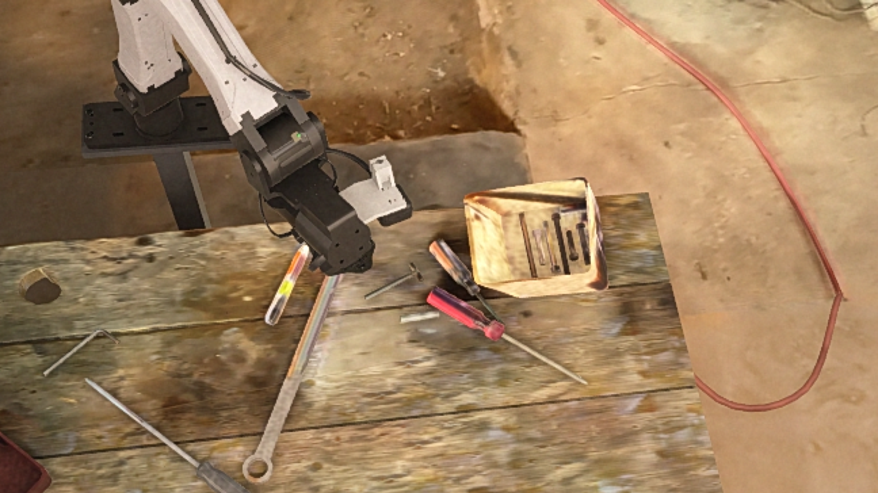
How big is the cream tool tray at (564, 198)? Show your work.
True size ≈ 14.8 cm
Edge pixels: (528, 184), (543, 294)
Size in pixels = √((543 − 528)² + (294 − 184)²) = 111 px
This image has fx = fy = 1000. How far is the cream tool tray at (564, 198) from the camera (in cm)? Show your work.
Distance from the camera = focal length × true size ÷ size in pixels = 1000 × 14.8 ÷ 111 = 133.3 cm
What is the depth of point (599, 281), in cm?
130.3
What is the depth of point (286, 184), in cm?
104.4
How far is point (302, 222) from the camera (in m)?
1.049
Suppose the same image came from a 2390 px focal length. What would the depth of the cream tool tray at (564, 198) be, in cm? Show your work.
Distance from the camera = focal length × true size ÷ size in pixels = 2390 × 14.8 ÷ 111 = 318.7 cm
